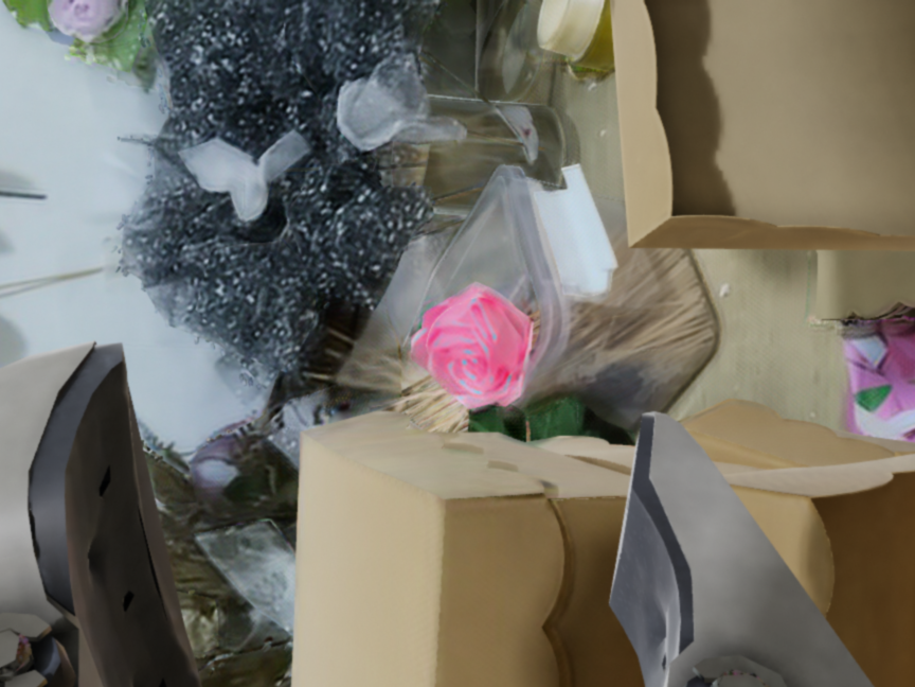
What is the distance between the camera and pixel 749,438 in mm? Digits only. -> 339
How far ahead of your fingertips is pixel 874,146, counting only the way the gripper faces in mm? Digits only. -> 175
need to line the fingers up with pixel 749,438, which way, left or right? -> right
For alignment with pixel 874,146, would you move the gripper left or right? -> right
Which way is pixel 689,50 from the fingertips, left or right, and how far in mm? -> 81 to the right
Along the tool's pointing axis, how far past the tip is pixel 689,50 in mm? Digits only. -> 189
